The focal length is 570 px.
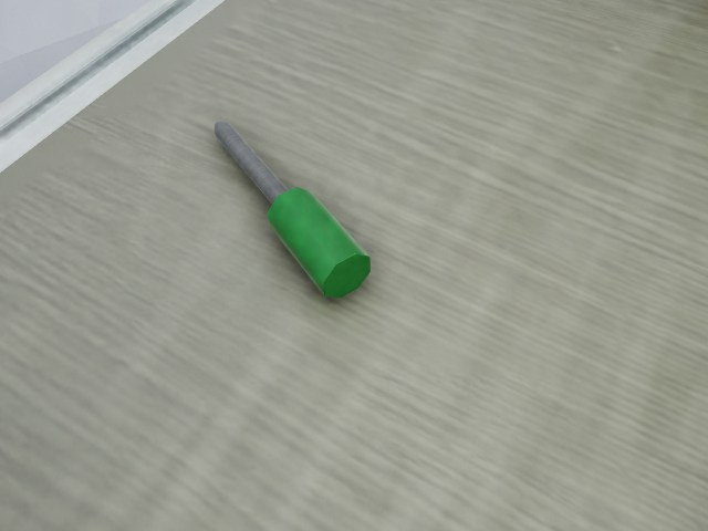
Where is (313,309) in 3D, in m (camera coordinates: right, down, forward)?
(-0.011, 0.011, 0.150)

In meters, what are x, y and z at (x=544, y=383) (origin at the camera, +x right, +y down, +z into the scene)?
(0.046, 0.028, 0.138)

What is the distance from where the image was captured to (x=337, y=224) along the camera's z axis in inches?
5.90

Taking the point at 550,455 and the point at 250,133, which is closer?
the point at 550,455

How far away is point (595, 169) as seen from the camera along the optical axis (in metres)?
0.180

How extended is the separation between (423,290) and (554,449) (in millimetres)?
50

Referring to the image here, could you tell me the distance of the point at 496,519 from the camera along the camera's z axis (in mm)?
120

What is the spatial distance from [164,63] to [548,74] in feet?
0.462

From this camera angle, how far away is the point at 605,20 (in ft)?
0.753

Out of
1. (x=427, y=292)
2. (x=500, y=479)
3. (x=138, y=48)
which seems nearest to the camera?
(x=500, y=479)

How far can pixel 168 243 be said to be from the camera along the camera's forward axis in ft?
0.530

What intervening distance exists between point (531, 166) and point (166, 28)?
0.556 ft

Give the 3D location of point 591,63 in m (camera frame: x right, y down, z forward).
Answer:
(0.088, -0.075, 0.213)

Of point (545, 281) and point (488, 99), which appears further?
point (488, 99)

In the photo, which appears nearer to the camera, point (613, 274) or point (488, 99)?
point (613, 274)

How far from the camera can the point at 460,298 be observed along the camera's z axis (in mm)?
152

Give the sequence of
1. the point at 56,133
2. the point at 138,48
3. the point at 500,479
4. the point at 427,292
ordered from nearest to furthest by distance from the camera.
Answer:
the point at 500,479 < the point at 427,292 < the point at 56,133 < the point at 138,48

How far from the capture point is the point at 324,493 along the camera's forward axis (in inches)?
4.83

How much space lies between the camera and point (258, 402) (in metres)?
0.135

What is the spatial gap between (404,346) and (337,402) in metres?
0.022

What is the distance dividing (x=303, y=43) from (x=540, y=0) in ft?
0.335

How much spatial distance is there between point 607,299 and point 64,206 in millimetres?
157

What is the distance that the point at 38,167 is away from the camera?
0.179 m
